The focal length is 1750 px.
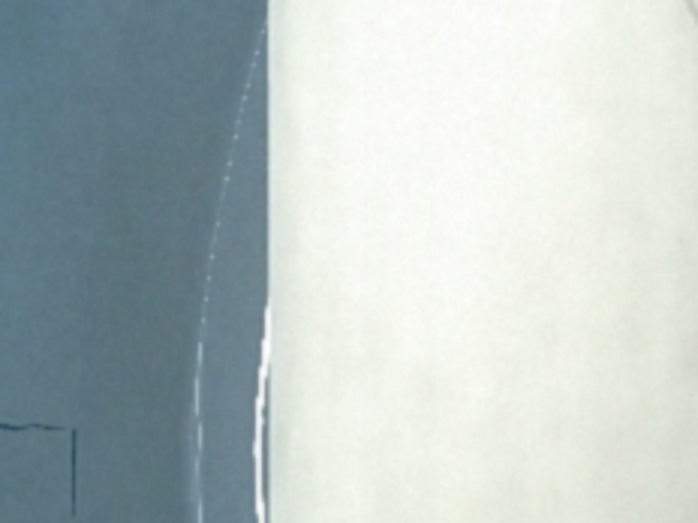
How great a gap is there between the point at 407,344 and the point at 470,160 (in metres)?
0.014

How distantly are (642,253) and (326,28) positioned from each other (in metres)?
0.030

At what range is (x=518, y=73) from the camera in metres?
0.129

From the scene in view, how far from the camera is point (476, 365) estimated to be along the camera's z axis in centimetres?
12.7

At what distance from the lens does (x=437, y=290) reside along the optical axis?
0.128 m

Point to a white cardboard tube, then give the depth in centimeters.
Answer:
(564, 338), 12.7 centimeters

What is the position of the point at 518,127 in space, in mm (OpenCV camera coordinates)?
(12, -10, 129)

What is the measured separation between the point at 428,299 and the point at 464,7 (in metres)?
0.022

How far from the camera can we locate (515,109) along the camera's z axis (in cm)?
12.9

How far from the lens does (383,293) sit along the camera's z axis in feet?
0.425

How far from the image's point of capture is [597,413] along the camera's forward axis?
12.7 cm

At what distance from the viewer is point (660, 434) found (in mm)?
130

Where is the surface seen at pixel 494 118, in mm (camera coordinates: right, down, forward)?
(11, -10, 129)

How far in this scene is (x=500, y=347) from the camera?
0.416 feet
